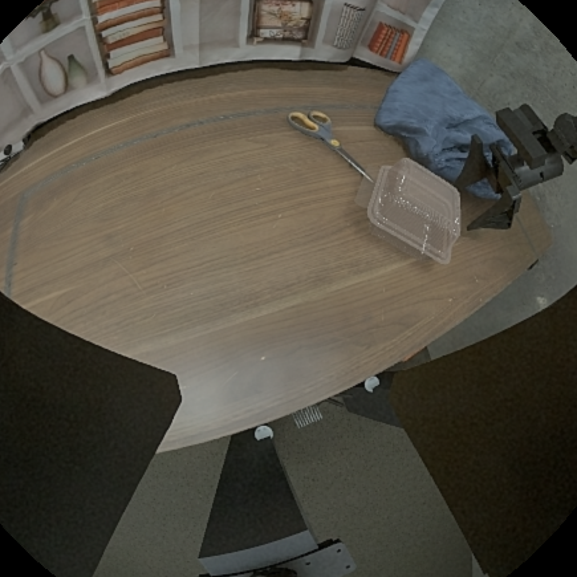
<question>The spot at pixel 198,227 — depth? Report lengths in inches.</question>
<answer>11.7 in</answer>
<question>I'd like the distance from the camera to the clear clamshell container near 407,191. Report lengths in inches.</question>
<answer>10.2 in</answer>
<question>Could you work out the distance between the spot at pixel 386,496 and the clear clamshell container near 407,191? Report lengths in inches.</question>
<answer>55.4 in</answer>
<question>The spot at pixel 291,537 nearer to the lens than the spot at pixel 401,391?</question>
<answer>nope</answer>
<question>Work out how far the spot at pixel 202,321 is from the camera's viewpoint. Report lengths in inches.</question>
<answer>10.3 in</answer>
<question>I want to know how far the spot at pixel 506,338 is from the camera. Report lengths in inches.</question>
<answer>1.3 in</answer>
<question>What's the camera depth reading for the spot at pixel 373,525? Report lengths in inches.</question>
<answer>34.0 in</answer>
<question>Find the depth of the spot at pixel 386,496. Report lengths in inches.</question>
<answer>36.7 in</answer>
